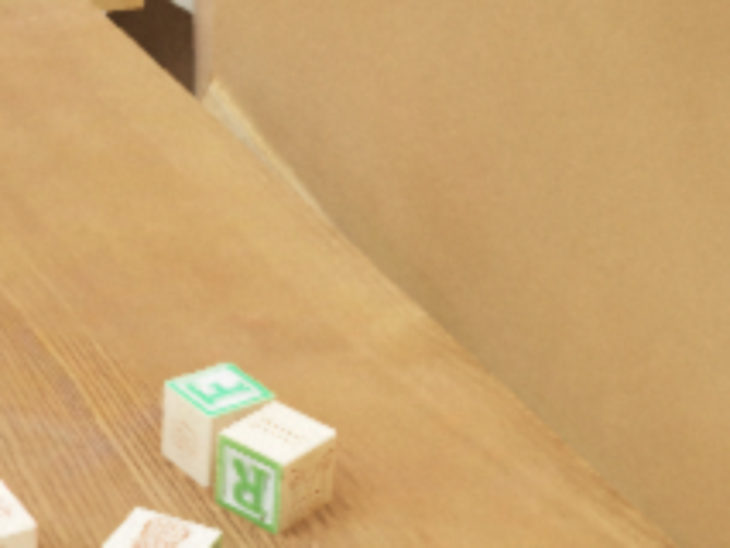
Guess how far the cube seen at 275,450 is from the lens. (in centimetres) Just the number.
Answer: 60.0
The spot at 388,142 is further than the spot at 714,426 by how much? (in centimetres) Just the number.
Answer: 23.5
What distance is the spot at 546,83 from the camera at? (in centimetres) Just the number.
Answer: 69.8
I want to know how far the spot at 601,22 is from the camera. (in centimetres) Just the number.
Answer: 65.5
The spot at 426,238 is how far from the camera? (in centimetres) Just the number.
Answer: 81.9
